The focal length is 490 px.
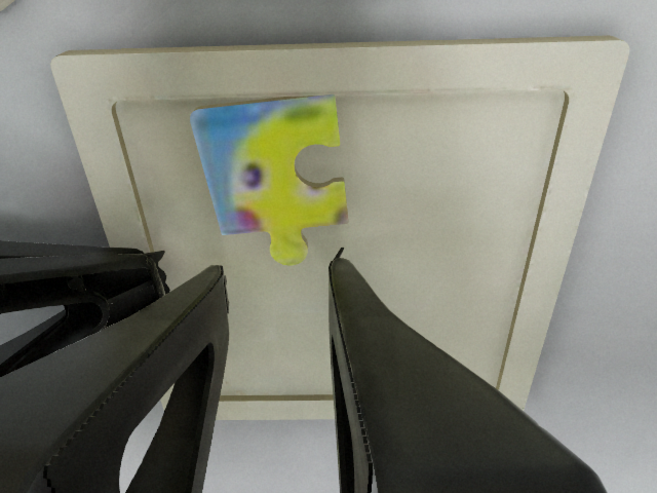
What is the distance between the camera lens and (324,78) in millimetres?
94

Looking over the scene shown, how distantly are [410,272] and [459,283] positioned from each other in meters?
0.013

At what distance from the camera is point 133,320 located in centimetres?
7.5

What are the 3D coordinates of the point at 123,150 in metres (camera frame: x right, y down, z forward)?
(-0.043, -0.020, 0.104)

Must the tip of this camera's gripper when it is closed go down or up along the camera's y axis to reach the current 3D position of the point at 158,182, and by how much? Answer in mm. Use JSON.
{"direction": "up", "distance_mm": 23}

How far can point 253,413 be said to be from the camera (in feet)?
0.493

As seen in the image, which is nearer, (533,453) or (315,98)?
(533,453)

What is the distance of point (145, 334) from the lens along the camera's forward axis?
70mm

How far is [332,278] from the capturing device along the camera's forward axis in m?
0.096

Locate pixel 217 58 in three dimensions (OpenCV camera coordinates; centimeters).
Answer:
(-2.1, -3.5, 9.2)

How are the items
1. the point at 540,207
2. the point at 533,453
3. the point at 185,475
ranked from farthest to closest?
the point at 540,207
the point at 185,475
the point at 533,453

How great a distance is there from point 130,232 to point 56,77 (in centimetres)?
3.6

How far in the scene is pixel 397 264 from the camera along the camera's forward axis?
0.121 metres

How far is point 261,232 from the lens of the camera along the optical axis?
0.382 ft

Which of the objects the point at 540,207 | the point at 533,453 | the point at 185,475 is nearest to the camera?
the point at 533,453

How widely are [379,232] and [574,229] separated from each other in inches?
1.74

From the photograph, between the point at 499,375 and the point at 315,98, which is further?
the point at 499,375

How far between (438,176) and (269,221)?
3.9cm

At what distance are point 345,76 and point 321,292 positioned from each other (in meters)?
0.055

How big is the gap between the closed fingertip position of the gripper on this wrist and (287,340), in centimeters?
2.8

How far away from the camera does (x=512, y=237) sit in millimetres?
116

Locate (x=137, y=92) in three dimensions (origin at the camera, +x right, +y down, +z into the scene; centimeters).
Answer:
(-3.7, -3.0, 9.6)

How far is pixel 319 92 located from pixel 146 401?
63mm

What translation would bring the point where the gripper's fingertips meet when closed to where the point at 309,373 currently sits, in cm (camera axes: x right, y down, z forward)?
(0.6, 2.8, 3.0)

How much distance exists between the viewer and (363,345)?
0.213 feet

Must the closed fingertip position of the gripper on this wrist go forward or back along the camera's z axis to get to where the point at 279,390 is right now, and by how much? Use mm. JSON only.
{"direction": "forward", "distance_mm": 34}

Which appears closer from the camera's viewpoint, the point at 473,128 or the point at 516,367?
the point at 473,128
